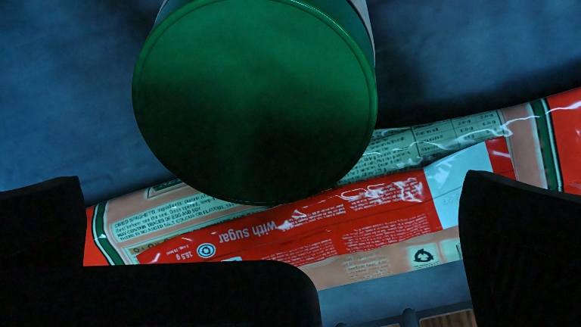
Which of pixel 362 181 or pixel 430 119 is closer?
pixel 362 181

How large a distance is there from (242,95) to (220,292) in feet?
0.33

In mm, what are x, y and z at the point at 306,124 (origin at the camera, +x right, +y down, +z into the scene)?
(4, -10, 158)

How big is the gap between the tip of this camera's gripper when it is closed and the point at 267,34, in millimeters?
41

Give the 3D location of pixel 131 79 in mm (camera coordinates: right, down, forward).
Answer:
(-67, -35, 248)

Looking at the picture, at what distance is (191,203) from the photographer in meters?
0.24

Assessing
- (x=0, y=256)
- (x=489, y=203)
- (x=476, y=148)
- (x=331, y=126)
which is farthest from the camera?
(x=476, y=148)

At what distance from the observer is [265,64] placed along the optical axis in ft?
0.49

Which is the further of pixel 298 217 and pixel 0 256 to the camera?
pixel 298 217

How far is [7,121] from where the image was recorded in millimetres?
263

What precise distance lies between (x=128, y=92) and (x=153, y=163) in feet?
0.12

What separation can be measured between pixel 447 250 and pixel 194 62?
14.7cm

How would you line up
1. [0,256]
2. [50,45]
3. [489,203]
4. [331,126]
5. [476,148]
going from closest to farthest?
[0,256], [489,203], [331,126], [476,148], [50,45]

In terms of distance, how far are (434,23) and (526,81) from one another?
0.05m

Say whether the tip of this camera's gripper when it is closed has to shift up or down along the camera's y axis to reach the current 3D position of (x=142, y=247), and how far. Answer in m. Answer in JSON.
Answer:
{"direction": "down", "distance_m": 0.025}

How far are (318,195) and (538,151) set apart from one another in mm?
83

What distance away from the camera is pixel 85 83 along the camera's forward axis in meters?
0.25

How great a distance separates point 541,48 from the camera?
233mm

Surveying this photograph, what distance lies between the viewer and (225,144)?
16.3 centimetres

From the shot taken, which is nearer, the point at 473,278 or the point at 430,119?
the point at 473,278

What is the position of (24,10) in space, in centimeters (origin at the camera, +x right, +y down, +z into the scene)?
(-10.4, -6.0, 23.3)

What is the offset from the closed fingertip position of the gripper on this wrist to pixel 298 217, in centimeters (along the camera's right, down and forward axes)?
(0.6, 1.1, 9.0)

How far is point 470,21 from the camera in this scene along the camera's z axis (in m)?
0.23

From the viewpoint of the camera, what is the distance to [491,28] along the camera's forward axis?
0.751 ft

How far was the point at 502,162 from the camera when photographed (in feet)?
0.72

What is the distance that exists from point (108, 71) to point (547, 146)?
0.575 feet

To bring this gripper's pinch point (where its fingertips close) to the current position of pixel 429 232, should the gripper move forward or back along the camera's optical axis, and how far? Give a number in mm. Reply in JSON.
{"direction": "forward", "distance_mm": 89}
